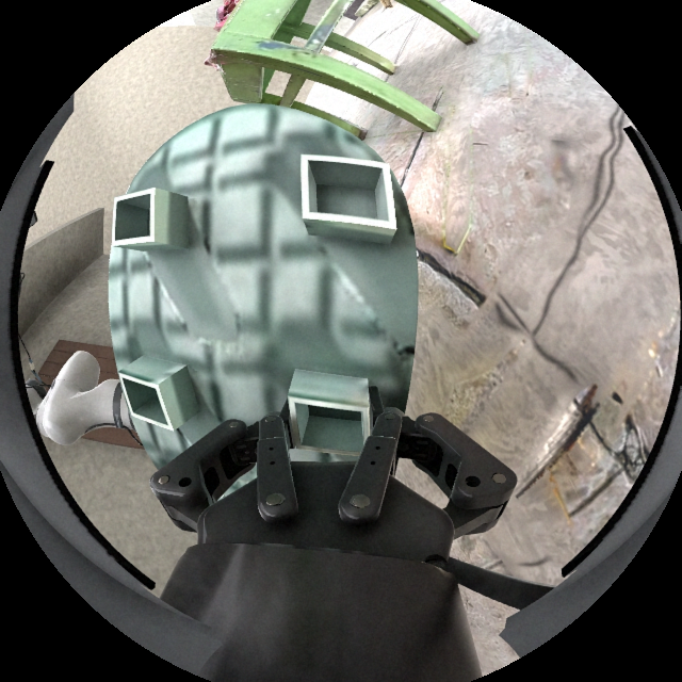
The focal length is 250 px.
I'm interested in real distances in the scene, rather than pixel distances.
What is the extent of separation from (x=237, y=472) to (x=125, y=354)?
0.155m

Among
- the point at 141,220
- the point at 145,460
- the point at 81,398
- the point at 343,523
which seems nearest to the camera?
the point at 343,523

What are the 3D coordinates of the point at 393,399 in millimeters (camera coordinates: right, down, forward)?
(35, 39, 163)

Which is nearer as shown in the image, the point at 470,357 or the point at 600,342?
the point at 600,342

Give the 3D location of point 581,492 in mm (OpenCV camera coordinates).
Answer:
(227, 143, 126)

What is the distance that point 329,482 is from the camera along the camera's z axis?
7.9 cm

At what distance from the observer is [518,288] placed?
0.228m

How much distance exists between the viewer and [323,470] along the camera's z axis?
0.086 meters

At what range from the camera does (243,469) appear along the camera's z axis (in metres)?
0.110

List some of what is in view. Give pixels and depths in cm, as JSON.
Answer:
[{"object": "green stool", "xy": [250, 81], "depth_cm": 29.6}]

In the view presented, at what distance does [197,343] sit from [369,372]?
120 millimetres

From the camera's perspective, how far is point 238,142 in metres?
0.123

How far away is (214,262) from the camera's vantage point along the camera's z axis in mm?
144

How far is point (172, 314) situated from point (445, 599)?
7.91 inches

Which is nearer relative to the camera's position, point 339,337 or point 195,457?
point 195,457

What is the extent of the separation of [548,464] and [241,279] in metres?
0.315

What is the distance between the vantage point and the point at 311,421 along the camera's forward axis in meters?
0.160

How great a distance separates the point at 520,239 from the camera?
8.76 inches
